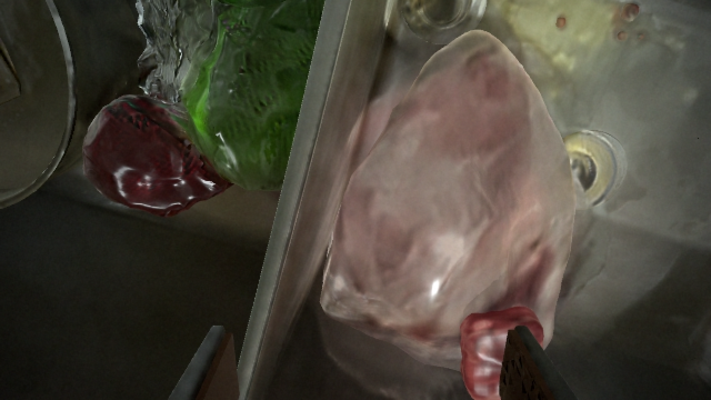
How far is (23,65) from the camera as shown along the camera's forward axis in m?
0.344

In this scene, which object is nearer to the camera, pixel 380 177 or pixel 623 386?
pixel 380 177

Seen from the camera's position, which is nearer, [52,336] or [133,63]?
[52,336]

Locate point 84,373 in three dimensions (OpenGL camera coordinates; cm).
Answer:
(-17.8, -11.5, -27.7)

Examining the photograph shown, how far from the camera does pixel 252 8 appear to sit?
317 mm

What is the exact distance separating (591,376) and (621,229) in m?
0.156

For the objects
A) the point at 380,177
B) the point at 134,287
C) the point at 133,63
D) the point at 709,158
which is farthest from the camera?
the point at 709,158

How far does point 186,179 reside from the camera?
0.346 m

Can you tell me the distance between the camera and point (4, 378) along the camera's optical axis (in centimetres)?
26.0

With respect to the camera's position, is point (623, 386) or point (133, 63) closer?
point (133, 63)

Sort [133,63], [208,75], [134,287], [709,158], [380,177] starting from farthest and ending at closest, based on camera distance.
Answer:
[709,158] > [133,63] > [134,287] > [208,75] > [380,177]

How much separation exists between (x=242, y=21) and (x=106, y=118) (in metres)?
0.127

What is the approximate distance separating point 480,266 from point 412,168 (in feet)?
0.268

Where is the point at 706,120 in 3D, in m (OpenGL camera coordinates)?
(0.342, 0.077, -0.410)

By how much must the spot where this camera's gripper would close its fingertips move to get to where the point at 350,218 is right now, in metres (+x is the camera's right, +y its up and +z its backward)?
(-0.008, 0.039, -0.155)

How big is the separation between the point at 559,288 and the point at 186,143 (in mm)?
359

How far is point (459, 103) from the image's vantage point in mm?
300

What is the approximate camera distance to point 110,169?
1.051 feet

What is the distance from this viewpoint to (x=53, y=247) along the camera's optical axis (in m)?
0.379

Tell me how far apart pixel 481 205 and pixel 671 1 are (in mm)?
285

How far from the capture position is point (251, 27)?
321 mm

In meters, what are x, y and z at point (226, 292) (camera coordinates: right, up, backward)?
(-0.119, -0.085, -0.387)

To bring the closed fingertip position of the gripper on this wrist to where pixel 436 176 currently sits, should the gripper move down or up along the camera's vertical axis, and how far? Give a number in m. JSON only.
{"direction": "up", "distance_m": 0.067}

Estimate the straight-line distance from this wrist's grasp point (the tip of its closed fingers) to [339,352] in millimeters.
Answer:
243

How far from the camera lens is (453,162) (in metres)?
0.280

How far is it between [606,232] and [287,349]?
0.356 meters

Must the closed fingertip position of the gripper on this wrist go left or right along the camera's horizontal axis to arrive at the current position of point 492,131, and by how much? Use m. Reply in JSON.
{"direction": "right", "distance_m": 0.096}
